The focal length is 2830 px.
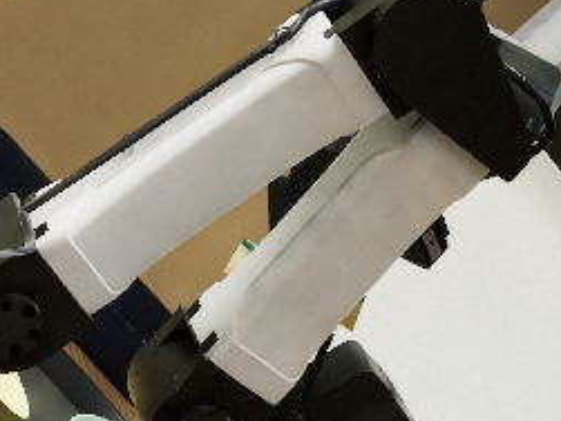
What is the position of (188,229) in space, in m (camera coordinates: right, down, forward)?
(-0.049, 0.010, 1.510)

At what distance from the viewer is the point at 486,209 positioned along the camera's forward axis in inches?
103.35

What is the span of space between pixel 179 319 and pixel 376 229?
12.9cm

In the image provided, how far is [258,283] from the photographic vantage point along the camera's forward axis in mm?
1547

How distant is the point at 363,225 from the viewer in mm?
1534

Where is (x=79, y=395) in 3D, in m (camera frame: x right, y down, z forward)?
(-0.152, 0.139, 2.138)

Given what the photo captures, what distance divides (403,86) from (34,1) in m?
1.19

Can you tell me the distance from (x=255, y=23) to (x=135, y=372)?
1142 mm

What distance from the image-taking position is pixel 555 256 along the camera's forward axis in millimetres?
2514

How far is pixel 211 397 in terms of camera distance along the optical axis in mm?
1547

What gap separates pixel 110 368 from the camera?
2.30m

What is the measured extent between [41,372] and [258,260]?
60.0cm

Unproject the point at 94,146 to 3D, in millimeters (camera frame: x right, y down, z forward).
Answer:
(-177, -61, 2710)

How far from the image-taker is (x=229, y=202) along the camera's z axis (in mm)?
1509

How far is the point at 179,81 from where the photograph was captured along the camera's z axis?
2.70m

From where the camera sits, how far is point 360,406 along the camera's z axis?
1589 mm
